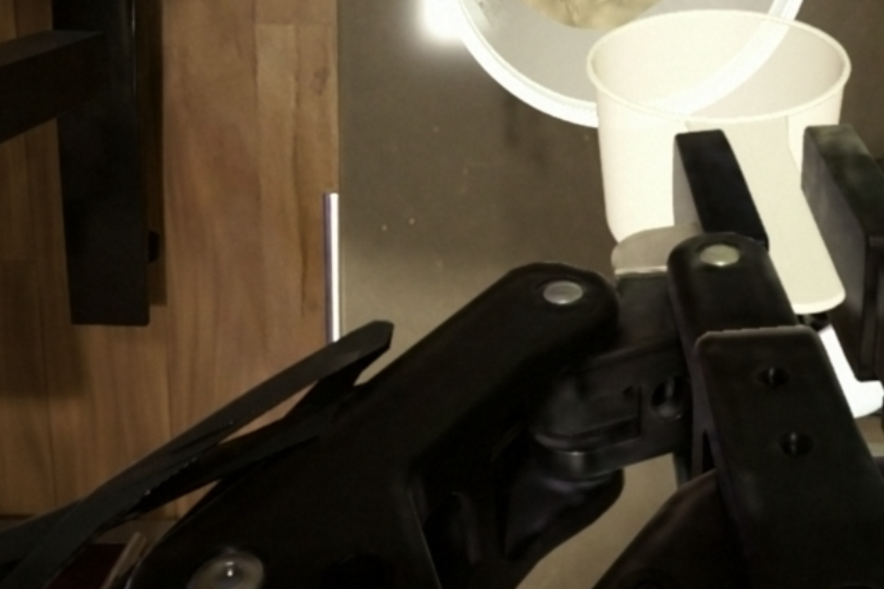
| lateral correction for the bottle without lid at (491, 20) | left |
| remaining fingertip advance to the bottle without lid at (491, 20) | 14.4 centimetres |
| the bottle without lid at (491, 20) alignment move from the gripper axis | left: 4.8 centimetres / down: 1.6 centimetres |
